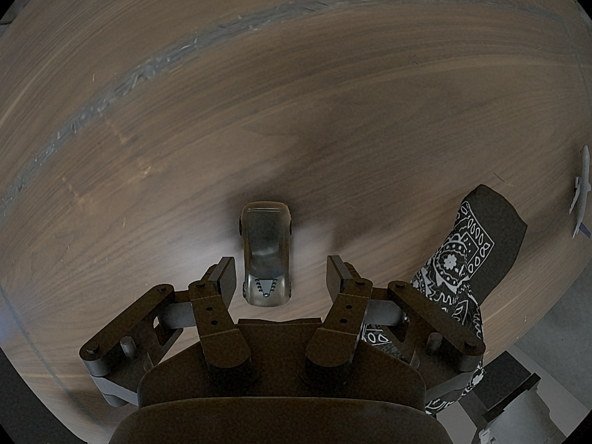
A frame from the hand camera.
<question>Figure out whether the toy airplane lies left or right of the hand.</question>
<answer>right</answer>
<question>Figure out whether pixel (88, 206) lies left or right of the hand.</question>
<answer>left</answer>
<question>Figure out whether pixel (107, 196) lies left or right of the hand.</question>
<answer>left</answer>
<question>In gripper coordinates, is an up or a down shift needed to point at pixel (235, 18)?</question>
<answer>up</answer>
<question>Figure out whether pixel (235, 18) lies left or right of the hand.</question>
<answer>left</answer>
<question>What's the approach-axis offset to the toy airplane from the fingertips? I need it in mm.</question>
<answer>29</answer>
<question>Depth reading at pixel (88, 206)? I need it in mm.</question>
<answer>160</answer>
